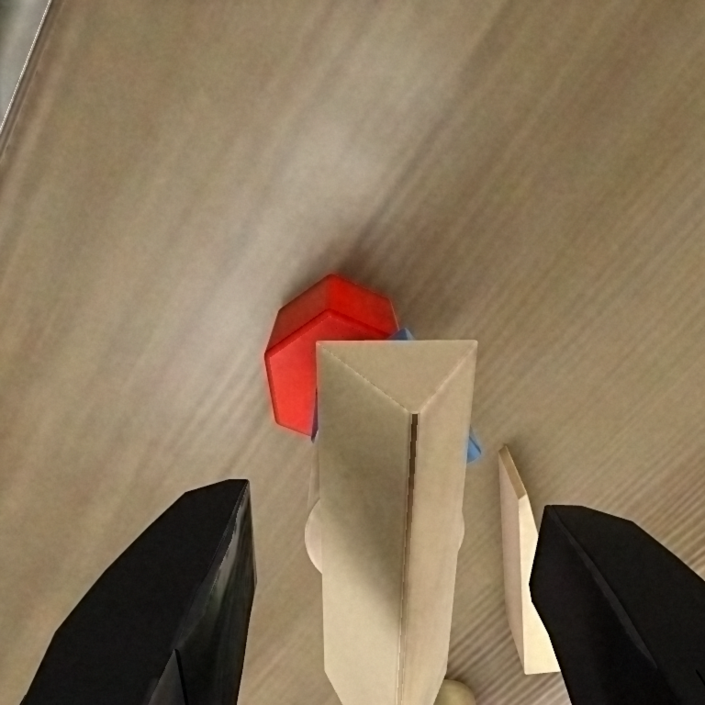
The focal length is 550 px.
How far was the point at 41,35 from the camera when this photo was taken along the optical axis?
0.150 m

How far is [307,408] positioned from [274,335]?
0.023 meters

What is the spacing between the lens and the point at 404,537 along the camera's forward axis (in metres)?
0.073

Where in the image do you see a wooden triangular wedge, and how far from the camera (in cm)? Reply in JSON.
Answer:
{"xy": [399, 560], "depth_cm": 7.5}

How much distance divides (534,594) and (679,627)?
0.035 meters

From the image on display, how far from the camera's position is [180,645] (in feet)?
0.196

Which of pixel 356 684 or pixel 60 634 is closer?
pixel 60 634

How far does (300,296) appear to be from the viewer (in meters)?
0.182

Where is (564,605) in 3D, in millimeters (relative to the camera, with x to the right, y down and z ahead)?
(34, 40, 88)

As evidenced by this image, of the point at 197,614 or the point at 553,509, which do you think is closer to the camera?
the point at 197,614

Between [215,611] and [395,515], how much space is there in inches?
1.01

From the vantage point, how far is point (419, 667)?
9.2 cm

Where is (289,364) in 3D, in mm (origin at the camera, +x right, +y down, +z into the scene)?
(-17, 3, 152)

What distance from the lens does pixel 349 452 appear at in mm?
83

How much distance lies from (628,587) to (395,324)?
9.9 centimetres

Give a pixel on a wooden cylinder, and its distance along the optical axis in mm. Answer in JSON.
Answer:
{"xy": [315, 530], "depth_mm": 101}

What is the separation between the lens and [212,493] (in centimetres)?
9.0

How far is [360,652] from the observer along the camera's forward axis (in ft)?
0.312

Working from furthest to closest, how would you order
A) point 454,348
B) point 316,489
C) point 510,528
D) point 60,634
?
point 510,528 > point 316,489 > point 454,348 > point 60,634
